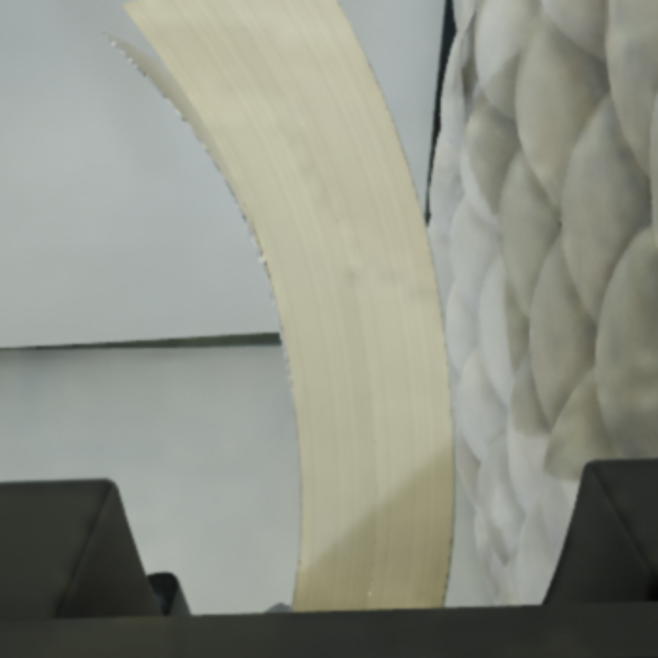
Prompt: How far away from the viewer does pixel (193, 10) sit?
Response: roughly 11.8 cm

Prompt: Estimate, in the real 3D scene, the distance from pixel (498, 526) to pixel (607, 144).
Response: roughly 22.4 cm

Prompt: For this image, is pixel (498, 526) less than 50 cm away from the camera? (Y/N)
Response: Y

